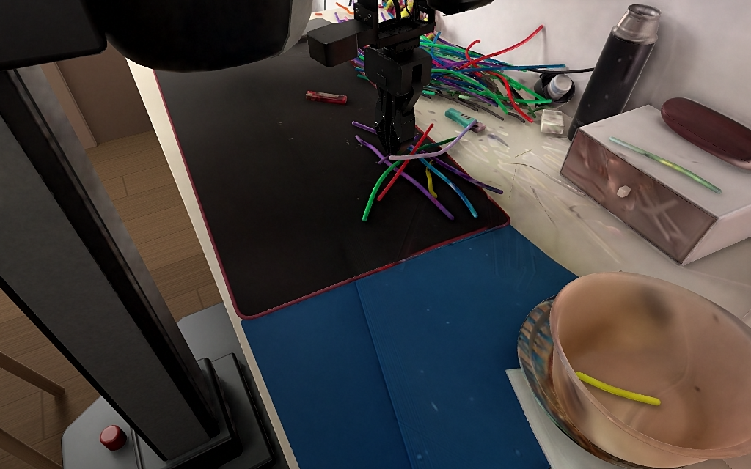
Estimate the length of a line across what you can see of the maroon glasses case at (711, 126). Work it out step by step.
Real size ~ 5.7 cm
Edge pixels: (700, 148), (718, 113)
Size in the image = sqrt((718 - 700)**2 + (148 - 113)**2) = 39 px
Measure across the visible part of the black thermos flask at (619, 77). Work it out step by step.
Real size ~ 6.6 cm
Edge pixels: (595, 66), (635, 85)
Size in the image = sqrt((635 - 595)**2 + (85 - 66)**2) = 44 px
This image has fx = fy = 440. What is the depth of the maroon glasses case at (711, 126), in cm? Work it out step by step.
Distance = focal length * real size / size in the image = 440 * 5.7 / 39 = 64.3 cm
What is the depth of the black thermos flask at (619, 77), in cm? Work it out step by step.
Distance = focal length * real size / size in the image = 440 * 6.6 / 44 = 66.0 cm
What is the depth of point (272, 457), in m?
0.804
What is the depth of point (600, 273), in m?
0.434
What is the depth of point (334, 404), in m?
0.439
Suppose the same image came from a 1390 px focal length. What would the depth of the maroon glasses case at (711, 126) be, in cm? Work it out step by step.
Distance = focal length * real size / size in the image = 1390 * 5.7 / 39 = 203.2 cm
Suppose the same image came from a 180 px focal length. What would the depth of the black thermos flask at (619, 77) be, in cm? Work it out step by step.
Distance = focal length * real size / size in the image = 180 * 6.6 / 44 = 27.0 cm
